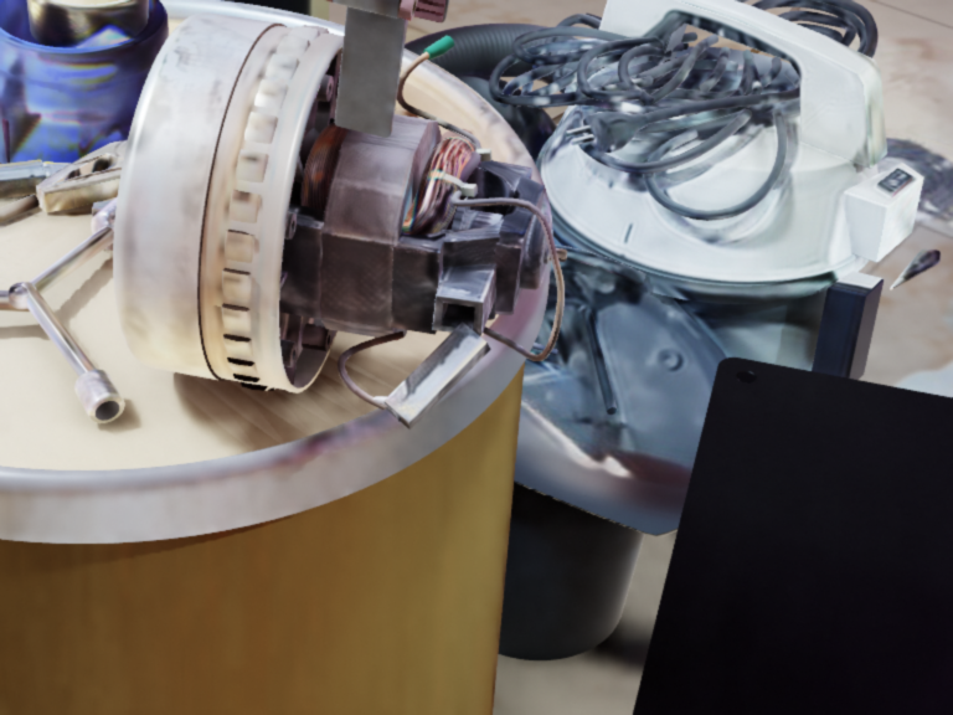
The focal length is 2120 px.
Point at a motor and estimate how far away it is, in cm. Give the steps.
Location: (245, 298)
Edge pixels: (116, 202), (554, 245)
Size in the image = √((554 − 116)² + (245 − 202)²) = 440 px
Actual size ≈ 16.9 cm
Depth = focal length × actual size / size in the image = 2120 × 16.9 / 440 = 81.4 cm
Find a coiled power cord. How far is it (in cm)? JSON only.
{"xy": [597, 130], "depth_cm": 147.2}
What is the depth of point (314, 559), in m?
0.881
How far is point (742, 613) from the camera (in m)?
1.158
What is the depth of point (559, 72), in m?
1.587
